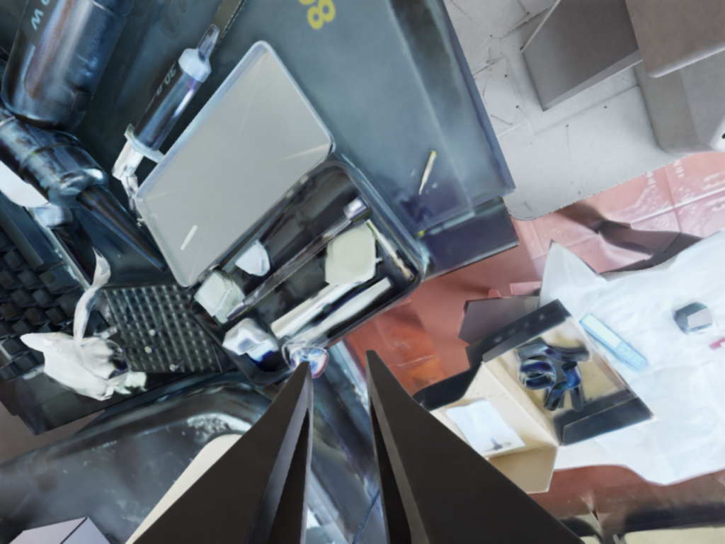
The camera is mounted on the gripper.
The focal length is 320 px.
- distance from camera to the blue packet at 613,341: 51 cm.
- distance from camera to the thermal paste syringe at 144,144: 23 cm.
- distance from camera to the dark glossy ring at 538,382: 55 cm.
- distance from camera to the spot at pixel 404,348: 111 cm.
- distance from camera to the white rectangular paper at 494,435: 58 cm.
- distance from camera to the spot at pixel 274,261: 22 cm.
